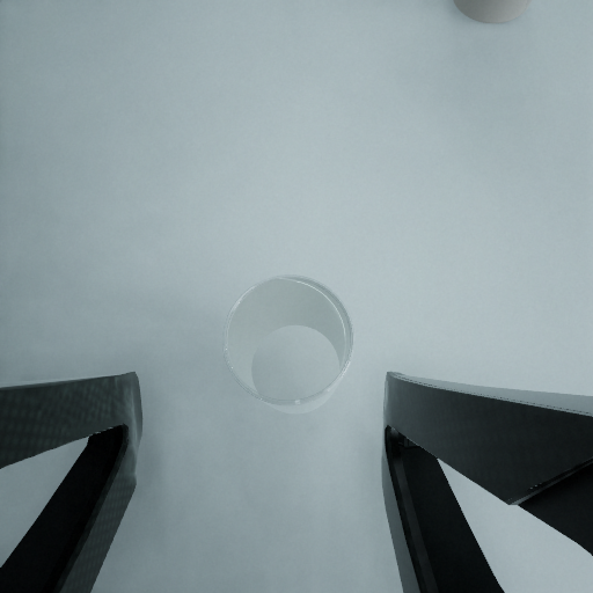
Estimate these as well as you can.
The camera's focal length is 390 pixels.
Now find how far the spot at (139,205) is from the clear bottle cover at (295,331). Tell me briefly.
8.2cm or so.

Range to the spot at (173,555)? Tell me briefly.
Maybe 9.4cm.

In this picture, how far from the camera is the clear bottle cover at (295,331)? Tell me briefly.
Somewhere near 6.8cm.

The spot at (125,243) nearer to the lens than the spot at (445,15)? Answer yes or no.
Yes

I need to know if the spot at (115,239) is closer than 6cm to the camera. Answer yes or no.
No

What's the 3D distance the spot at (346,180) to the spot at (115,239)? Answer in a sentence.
That's roughly 7.4cm.

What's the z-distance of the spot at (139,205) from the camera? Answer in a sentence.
Its depth is about 12.4cm.

